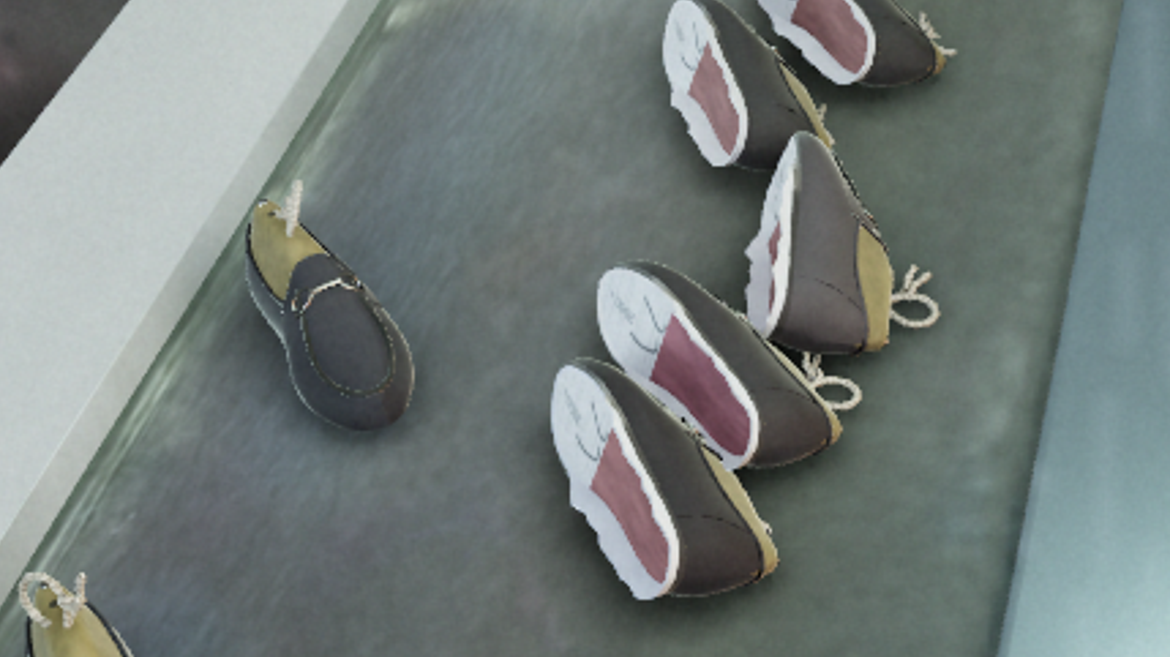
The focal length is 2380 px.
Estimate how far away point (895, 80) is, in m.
1.926
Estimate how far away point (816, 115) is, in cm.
189.4
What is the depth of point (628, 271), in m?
1.682
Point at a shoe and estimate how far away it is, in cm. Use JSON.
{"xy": [306, 295], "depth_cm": 171.0}
